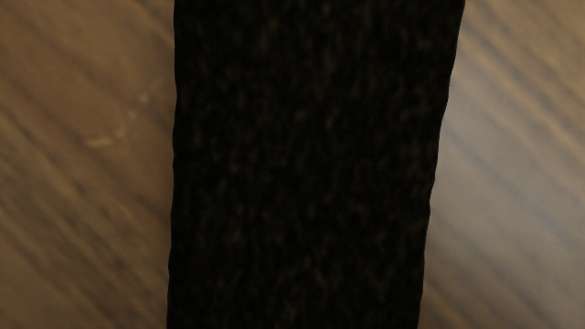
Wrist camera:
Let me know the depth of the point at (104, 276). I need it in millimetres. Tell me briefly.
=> 116 millimetres from the camera.
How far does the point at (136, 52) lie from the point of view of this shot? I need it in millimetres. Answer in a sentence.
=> I'd say 116 millimetres.
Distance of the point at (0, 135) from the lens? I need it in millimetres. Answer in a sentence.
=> Its depth is about 116 millimetres.
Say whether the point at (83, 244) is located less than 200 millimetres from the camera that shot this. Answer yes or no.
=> yes
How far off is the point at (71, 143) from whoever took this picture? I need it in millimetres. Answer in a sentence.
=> It's roughly 116 millimetres from the lens.
